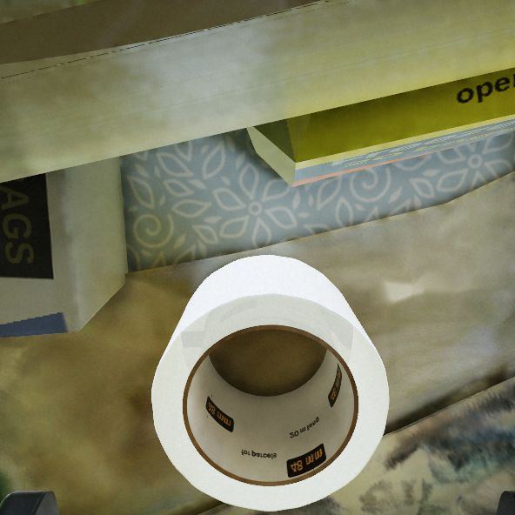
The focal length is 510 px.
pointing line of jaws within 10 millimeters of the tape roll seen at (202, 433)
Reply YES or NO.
NO

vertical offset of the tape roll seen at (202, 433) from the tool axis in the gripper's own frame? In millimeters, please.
Down: 19 millimeters

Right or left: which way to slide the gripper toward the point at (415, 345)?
Right

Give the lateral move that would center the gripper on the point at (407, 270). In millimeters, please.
Right: 44 millimeters

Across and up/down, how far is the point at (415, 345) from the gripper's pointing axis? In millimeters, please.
Right: 48 millimeters, down: 21 millimeters

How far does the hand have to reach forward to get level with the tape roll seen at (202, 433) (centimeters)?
3 centimeters

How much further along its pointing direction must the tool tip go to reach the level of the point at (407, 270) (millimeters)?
83 millimeters

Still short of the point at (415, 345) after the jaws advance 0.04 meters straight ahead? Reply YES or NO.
YES

